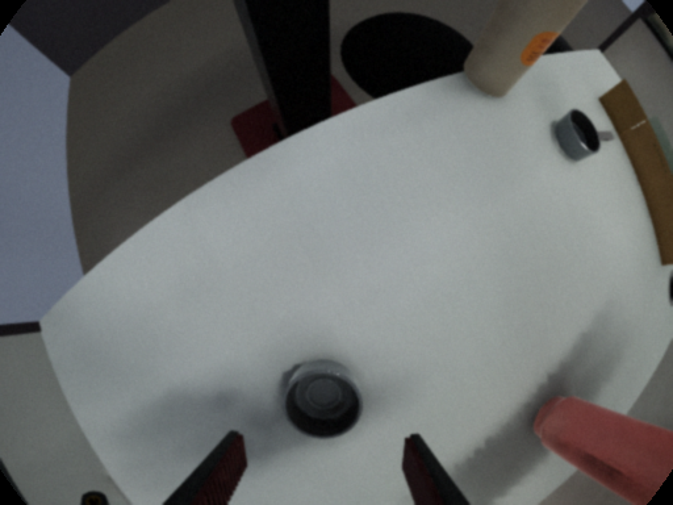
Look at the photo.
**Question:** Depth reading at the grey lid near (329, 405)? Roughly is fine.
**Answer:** 0.18m

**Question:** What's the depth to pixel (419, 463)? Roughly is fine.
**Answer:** 0.09m

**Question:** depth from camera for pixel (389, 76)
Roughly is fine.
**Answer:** 0.56m

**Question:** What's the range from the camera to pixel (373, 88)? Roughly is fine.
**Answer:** 0.57m

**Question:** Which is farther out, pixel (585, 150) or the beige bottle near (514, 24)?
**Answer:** pixel (585, 150)

